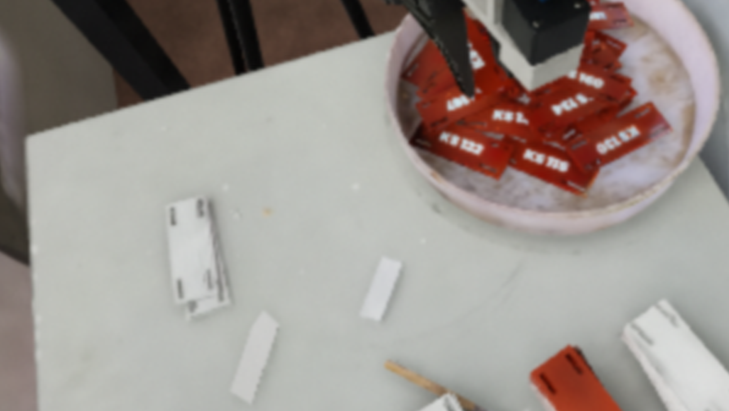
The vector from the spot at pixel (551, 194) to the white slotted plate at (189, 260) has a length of 9.7 in.
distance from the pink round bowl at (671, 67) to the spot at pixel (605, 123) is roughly 3.1 in
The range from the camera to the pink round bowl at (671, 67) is 17.7 in.
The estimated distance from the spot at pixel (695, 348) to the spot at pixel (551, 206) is 5.2 in.
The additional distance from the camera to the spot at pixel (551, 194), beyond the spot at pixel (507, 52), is 4.8 in.
